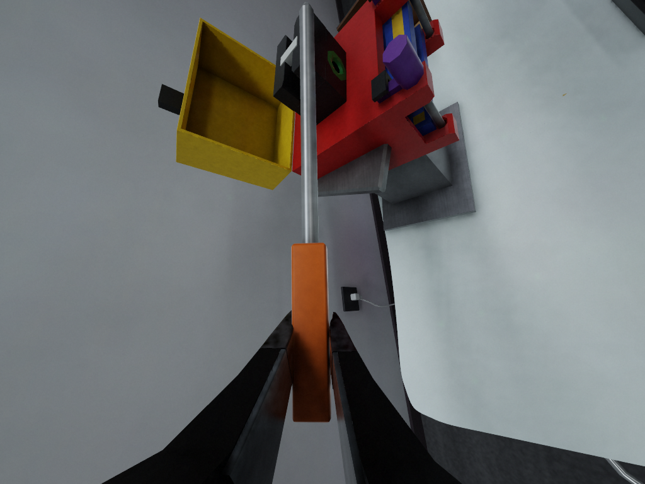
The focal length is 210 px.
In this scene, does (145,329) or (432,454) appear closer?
(145,329)

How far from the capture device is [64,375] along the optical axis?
1.024ft

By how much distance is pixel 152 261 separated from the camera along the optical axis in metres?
0.423

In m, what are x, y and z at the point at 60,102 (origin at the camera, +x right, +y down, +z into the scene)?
(-0.486, -0.259, 0.397)

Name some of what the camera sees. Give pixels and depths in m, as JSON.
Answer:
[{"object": "orange-handled rod", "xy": [313, 363], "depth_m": 0.089}, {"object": "purple-headed fastener", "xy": [403, 53], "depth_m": 0.129}]

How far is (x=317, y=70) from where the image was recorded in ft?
0.565

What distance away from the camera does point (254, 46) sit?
2.785ft

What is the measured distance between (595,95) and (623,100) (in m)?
0.023

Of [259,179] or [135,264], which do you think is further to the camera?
[135,264]

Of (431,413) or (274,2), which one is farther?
(274,2)

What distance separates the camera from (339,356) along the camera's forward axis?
0.075m

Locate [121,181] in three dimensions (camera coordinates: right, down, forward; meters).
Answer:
(-0.401, -0.121, 0.426)

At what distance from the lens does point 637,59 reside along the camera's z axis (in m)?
0.219

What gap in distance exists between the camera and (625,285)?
0.657ft

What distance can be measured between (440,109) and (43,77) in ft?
2.340

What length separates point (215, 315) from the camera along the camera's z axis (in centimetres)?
47.3

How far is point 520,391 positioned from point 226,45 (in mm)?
504

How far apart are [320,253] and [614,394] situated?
315 millimetres
